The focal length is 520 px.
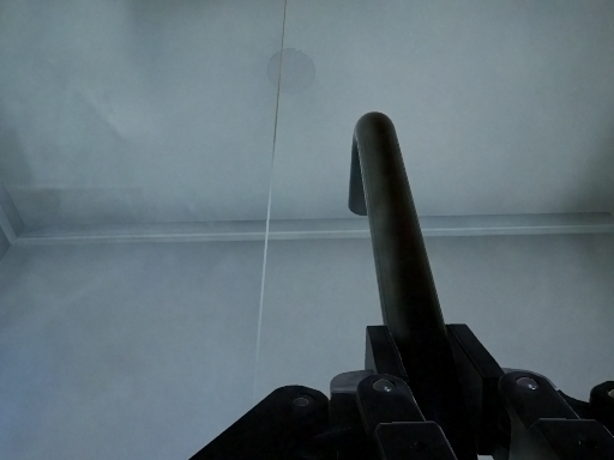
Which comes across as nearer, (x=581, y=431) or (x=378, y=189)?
(x=581, y=431)

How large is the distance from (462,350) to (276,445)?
0.07 metres

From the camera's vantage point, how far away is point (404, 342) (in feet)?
0.50

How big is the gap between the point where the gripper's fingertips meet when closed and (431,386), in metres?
0.03

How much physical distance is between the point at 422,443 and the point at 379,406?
20 mm

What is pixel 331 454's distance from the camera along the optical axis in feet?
0.38

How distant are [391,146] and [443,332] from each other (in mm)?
98

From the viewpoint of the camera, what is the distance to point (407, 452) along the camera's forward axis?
8.8 cm

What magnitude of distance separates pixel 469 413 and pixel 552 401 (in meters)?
0.03

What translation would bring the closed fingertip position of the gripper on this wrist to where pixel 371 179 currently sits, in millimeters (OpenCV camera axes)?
(-8, -60, 49)

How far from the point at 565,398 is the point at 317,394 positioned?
0.193 feet

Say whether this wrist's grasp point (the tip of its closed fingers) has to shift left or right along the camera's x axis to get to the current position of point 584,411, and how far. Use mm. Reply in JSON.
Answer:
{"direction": "right", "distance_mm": 28}

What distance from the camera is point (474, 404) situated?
0.14 meters

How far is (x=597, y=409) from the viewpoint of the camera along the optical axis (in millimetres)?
113

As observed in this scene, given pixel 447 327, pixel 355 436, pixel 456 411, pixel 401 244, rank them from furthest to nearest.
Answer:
pixel 401 244
pixel 447 327
pixel 456 411
pixel 355 436

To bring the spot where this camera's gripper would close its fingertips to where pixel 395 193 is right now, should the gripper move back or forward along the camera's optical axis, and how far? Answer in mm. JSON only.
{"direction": "forward", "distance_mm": 36}

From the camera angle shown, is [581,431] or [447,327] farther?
[447,327]

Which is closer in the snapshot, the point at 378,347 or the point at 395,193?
the point at 378,347

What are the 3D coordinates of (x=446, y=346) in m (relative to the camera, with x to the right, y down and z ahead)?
(0.040, 0.034, 0.152)

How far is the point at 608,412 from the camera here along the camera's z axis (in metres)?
0.11

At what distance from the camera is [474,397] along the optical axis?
135 mm

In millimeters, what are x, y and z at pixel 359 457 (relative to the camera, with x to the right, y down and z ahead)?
(12, 52, 120)

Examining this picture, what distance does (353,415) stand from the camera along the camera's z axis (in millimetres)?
118

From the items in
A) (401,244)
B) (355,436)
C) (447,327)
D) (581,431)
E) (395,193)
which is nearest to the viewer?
(581,431)

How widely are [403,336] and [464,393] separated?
2.3cm

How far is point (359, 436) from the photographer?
11.4cm

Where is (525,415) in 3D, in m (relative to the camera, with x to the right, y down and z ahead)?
(0.044, 0.037, 0.106)
